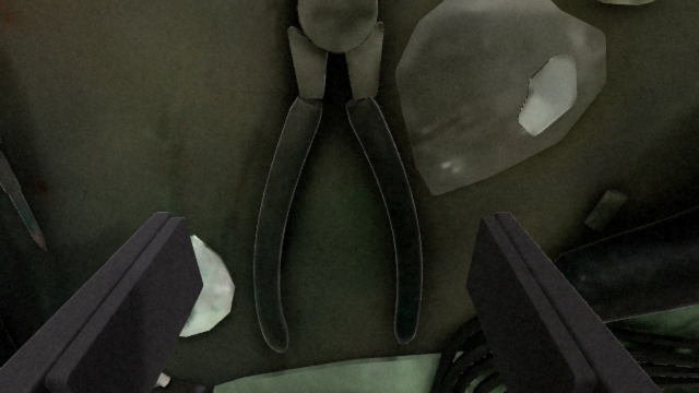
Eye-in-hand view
The camera sees the point at <379, 152> at a depth of 13.2 cm.
From the viewpoint of this photo, the point at <649, 343> is 17.7 cm away.
The estimated depth of the point at <501, 364> from the camera is 7.2 cm.
